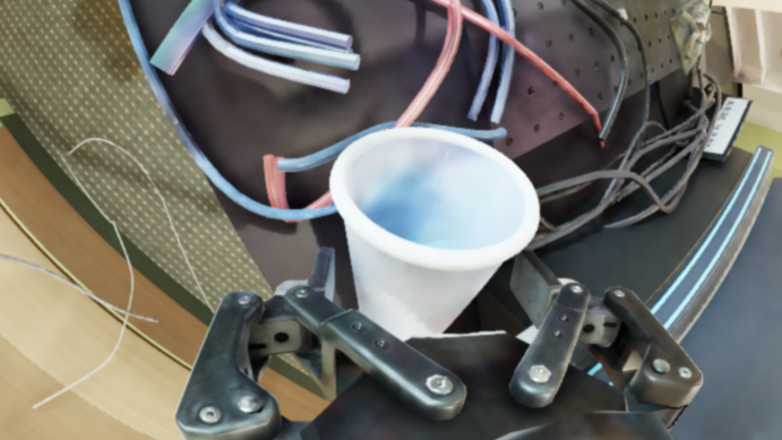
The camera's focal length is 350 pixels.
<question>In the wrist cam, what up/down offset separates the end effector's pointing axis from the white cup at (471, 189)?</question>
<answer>Up: 3.1 centimeters.</answer>
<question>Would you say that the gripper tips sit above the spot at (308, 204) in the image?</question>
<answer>No.</answer>
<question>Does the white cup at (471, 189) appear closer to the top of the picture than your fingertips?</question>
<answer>Yes.</answer>
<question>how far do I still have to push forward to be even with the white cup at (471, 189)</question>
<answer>About 1.1 centimeters.</answer>
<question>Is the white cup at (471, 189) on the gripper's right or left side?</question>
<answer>Right.</answer>
